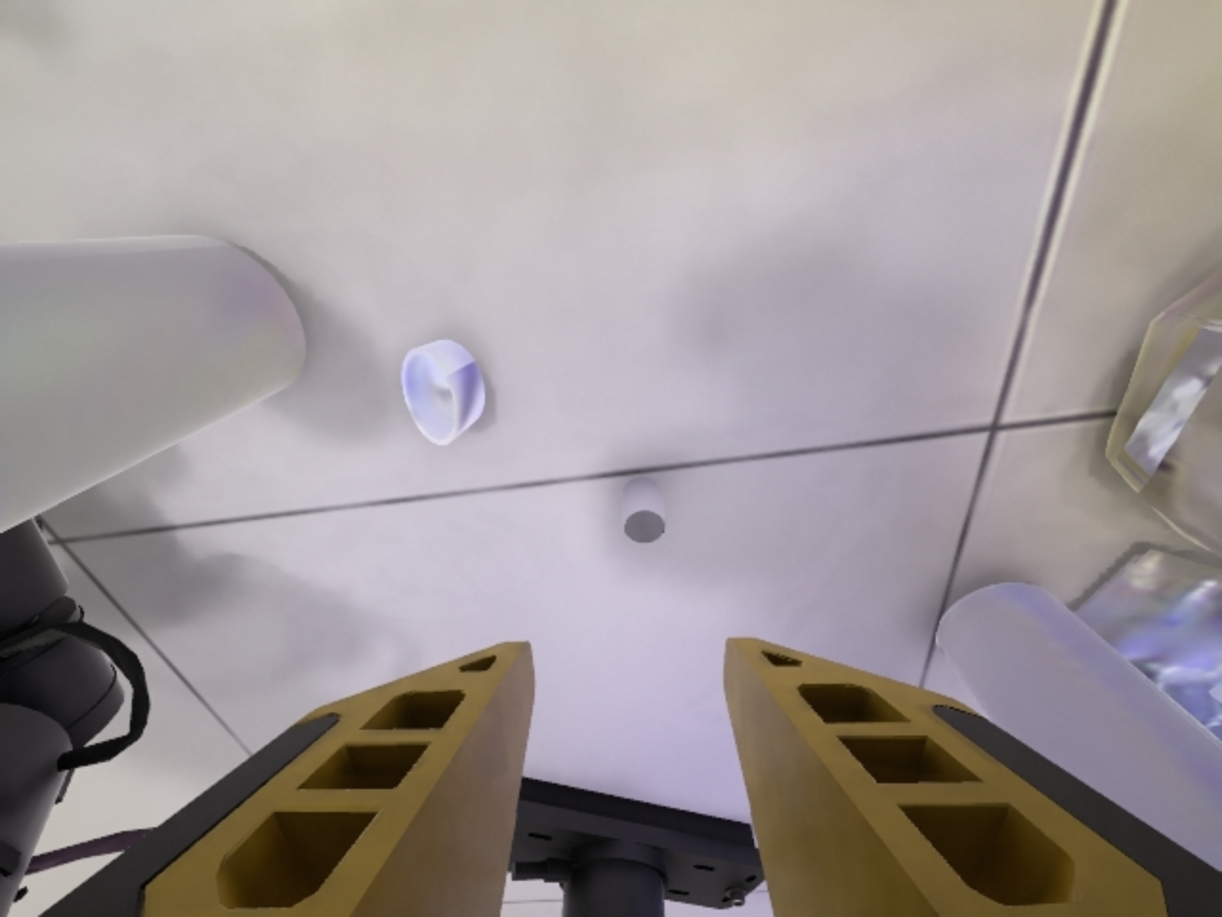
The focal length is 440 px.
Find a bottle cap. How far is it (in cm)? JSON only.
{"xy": [436, 379], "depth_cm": 15.9}
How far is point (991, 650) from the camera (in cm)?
18.1
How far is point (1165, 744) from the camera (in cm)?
13.4
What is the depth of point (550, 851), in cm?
27.6
